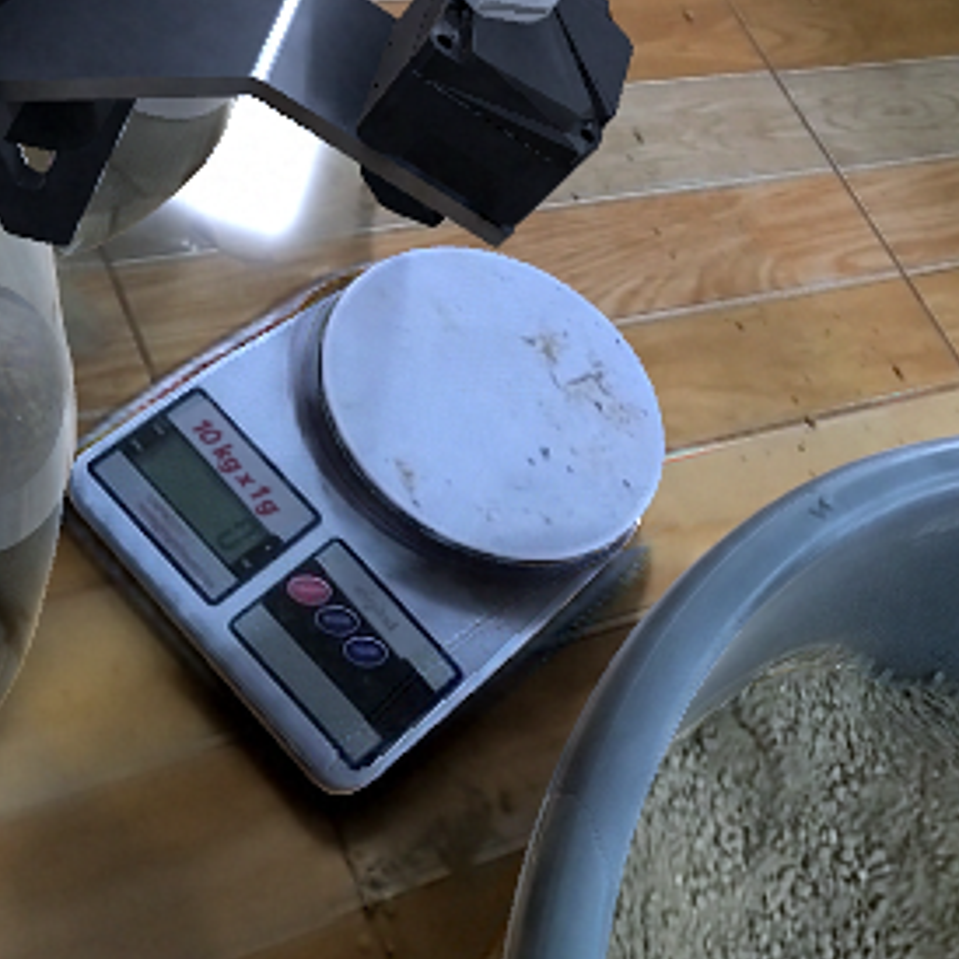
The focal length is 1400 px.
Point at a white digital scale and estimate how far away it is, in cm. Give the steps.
Pixel: (365, 449)
Opposite edges: (270, 331), (531, 633)
Size in the image = √((531 − 270)² + (633 − 331)²) = 399 px
Real size ≈ 14.6 cm
Distance from the camera = focal length × real size / size in the image = 1400 × 14.6 / 399 = 51.2 cm
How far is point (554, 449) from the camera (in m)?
0.51
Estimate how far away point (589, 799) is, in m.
0.30
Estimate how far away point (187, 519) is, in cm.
47.9
